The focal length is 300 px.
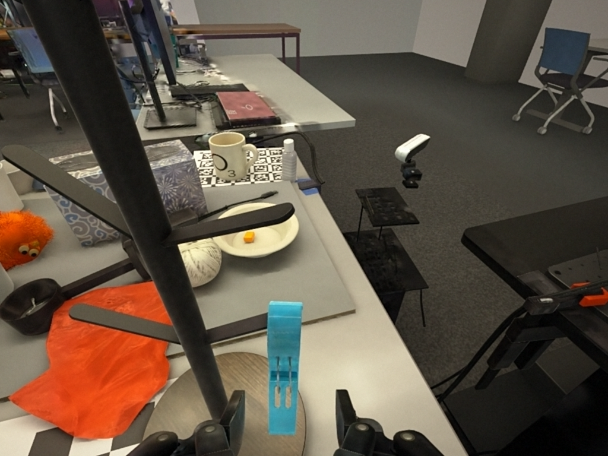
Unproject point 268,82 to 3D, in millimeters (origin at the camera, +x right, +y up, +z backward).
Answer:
(-183, 752, -1580)

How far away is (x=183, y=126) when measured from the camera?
3.429 feet

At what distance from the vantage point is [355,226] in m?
1.843

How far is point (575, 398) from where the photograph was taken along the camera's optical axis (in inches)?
19.13

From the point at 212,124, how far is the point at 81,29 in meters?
1.065

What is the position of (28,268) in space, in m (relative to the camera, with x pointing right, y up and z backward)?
(-0.468, -0.068, -0.517)

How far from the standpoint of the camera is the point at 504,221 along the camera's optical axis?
55.6 cm

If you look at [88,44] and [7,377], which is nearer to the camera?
[88,44]

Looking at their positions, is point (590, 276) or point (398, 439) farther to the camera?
point (590, 276)

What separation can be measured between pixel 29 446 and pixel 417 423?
41.7 centimetres

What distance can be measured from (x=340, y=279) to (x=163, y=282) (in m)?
0.373

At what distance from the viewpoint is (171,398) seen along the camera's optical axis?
34.7cm

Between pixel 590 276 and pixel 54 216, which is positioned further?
pixel 54 216

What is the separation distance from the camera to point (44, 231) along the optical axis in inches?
21.20

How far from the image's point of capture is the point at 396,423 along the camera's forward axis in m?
0.343

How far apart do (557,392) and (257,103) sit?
1378mm

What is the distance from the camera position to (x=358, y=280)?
0.511m
